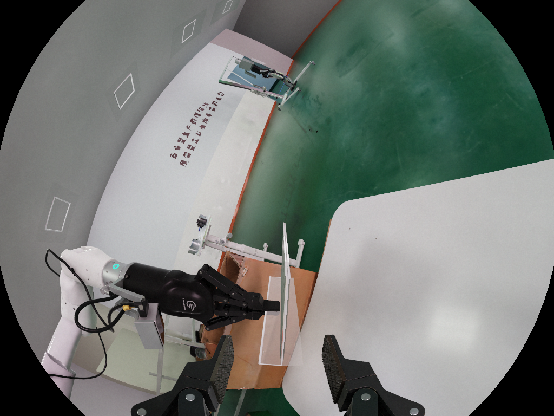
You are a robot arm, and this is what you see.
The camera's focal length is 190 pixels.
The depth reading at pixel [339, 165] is 1.829 m.
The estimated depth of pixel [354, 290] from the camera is 0.366 m.
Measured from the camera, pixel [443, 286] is 0.205 m away.
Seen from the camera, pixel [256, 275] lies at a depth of 0.440 m.
